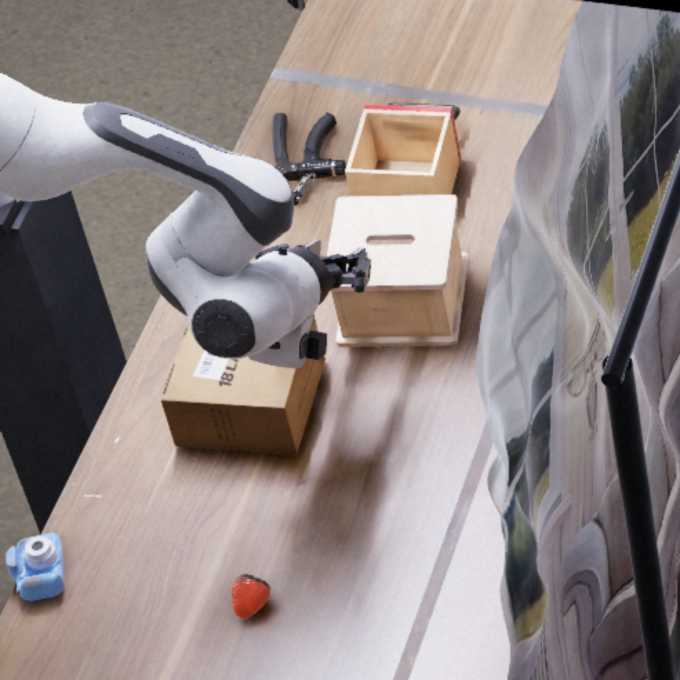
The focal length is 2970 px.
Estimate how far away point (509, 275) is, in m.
2.48
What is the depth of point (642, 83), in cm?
298.4
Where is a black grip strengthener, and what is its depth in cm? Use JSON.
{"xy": [319, 168], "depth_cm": 381.1}
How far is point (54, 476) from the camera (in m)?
4.21
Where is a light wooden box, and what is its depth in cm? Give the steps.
Pixel: (422, 315)
Edge pixels: (396, 196), (399, 346)
Size in the image = √((399 - 396)² + (346 - 196)²) = 150 px
Real size ≈ 18.4 cm
Depth = focal length × real size / size in the image = 2970 × 18.4 / 150 = 364.3 cm
